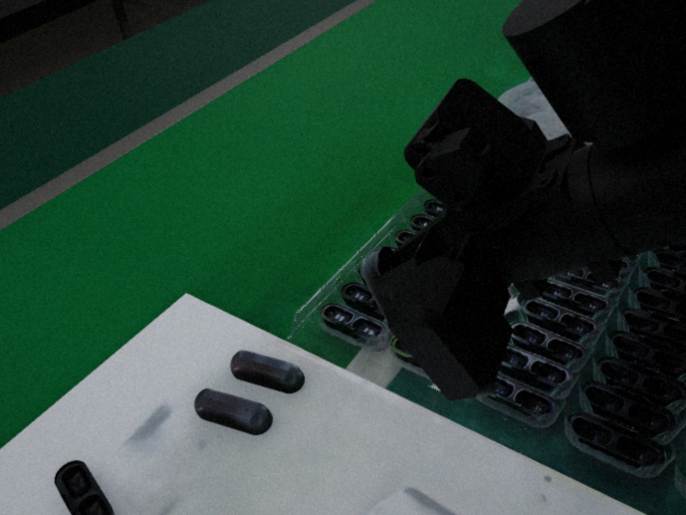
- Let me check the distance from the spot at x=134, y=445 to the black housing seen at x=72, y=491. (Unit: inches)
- 2.1 inches.
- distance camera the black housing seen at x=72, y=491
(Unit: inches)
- 17.3 inches.
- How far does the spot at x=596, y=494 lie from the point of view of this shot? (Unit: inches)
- 16.3 inches.
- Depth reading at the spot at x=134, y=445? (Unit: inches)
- 18.8 inches.
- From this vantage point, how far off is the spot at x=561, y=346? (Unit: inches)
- 20.3 inches.
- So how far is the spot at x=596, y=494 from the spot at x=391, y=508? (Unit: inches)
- 5.4 inches.
